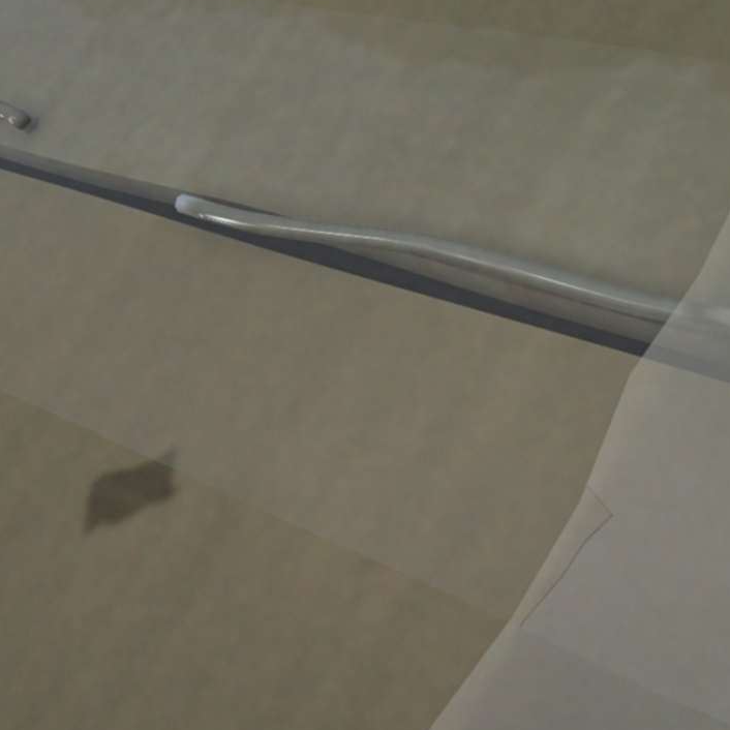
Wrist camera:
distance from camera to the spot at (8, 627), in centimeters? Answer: Approximately 12.8 cm
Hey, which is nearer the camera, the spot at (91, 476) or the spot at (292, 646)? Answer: The spot at (292, 646)
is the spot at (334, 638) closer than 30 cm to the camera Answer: Yes
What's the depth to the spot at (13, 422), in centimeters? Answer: Approximately 14.1 cm
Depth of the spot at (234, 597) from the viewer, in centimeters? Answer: Approximately 11.6 cm
